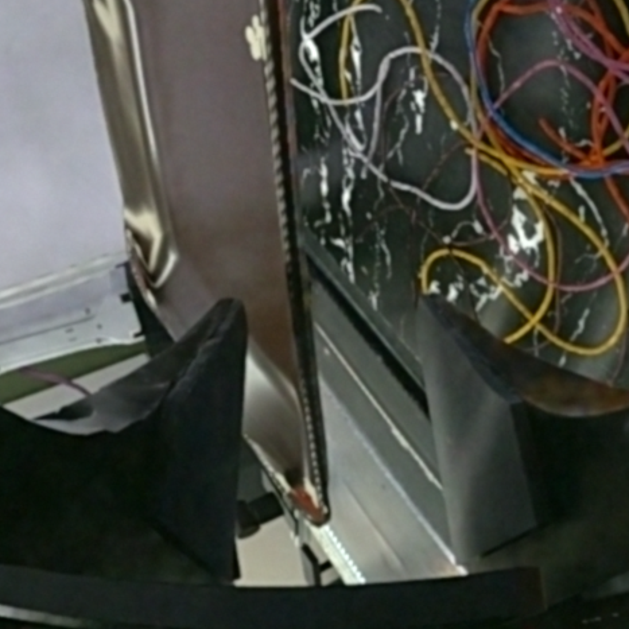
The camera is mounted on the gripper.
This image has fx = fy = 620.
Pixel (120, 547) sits 6.8 cm from the camera.
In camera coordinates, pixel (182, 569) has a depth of 9.4 cm.
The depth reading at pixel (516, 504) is 7.7 cm.
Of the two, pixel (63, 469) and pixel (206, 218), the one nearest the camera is pixel (63, 469).
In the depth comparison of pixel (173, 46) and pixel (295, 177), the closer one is pixel (295, 177).
